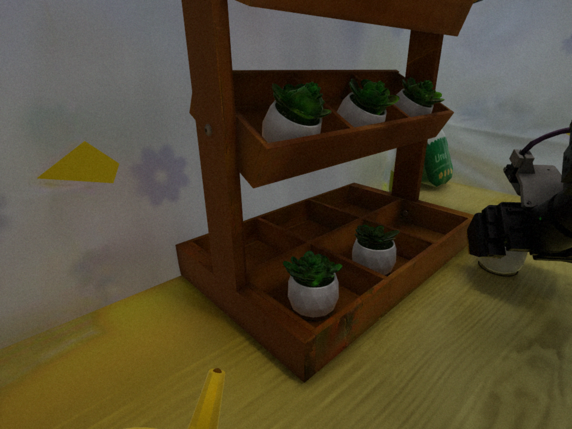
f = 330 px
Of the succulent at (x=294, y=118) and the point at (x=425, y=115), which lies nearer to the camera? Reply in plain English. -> The succulent at (x=294, y=118) is closer to the camera.
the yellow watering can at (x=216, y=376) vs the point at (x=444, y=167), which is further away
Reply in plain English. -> The point at (x=444, y=167), it's more distant.
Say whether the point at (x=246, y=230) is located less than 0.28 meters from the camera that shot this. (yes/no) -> no
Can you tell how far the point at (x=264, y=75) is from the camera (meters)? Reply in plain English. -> Depth: 0.385 meters.
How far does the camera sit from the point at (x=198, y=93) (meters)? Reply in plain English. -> It's about 0.312 meters away.
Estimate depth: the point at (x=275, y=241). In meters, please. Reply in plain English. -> It's about 0.529 meters away.
